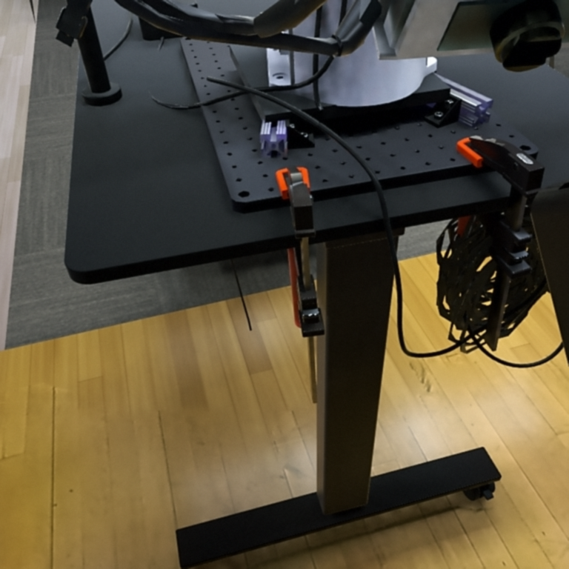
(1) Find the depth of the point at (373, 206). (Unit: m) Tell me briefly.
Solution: It's about 0.514 m away.
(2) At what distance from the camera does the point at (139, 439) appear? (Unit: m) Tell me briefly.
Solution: Roughly 1.253 m from the viewpoint.
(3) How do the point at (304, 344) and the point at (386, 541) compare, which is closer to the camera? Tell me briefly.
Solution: The point at (386, 541) is closer to the camera.
